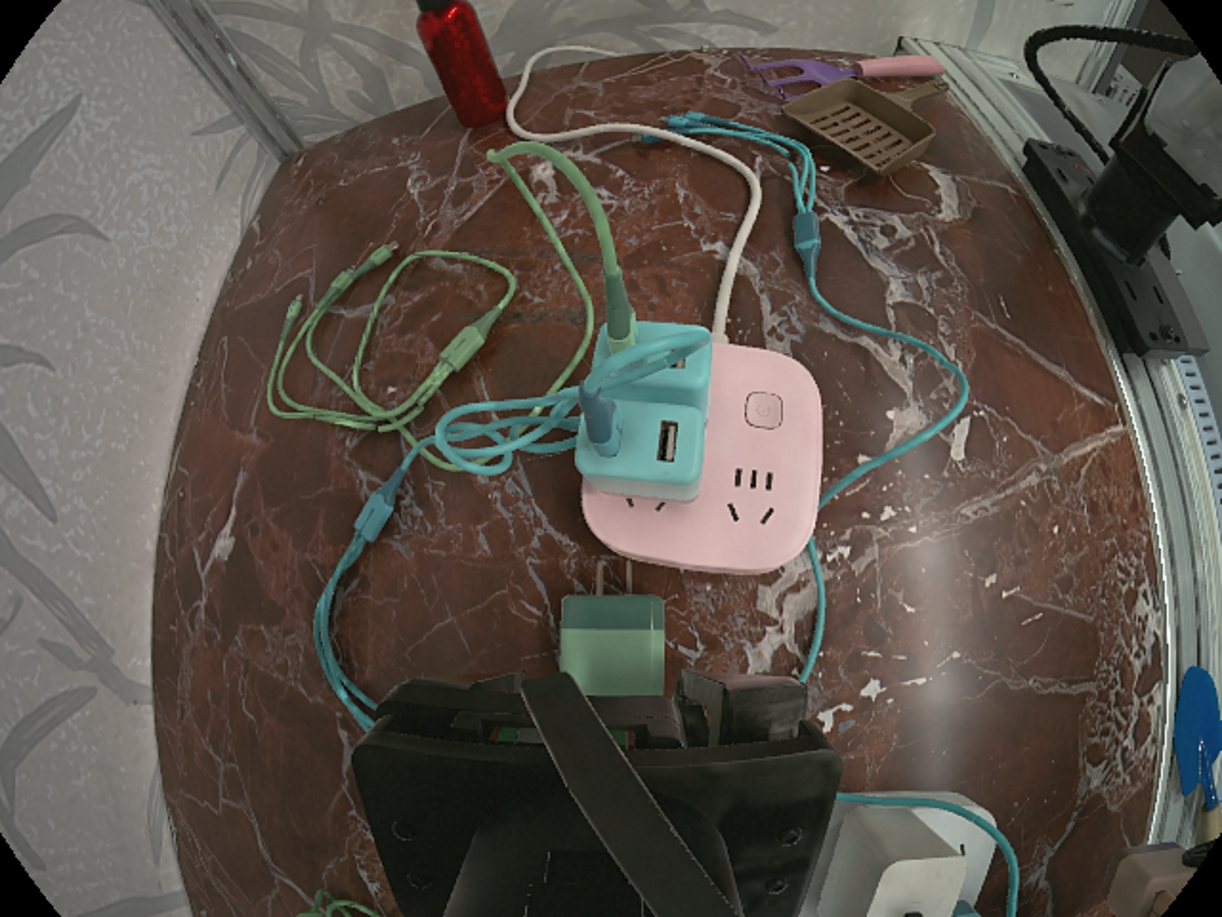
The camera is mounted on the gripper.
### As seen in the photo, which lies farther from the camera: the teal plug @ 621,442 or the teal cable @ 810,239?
teal cable

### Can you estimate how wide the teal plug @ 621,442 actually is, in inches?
1.6

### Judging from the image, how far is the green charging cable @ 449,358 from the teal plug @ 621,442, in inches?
5.6

